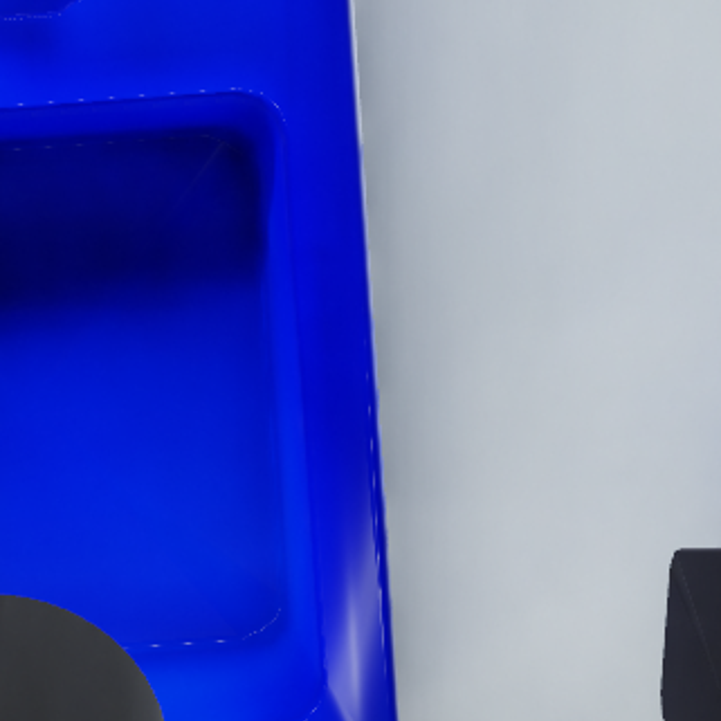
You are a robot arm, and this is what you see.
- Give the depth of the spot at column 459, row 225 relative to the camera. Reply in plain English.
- The depth is 20.3 cm.
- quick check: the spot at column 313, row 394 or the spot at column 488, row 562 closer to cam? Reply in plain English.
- The spot at column 313, row 394 is in front.
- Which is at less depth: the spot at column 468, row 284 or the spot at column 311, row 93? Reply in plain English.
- Going with the spot at column 311, row 93.
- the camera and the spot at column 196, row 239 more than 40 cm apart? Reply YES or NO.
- NO.
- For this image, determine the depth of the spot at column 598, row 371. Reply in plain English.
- That's 20.7 cm.
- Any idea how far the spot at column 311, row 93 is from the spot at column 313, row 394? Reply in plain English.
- Around 3.1 cm.
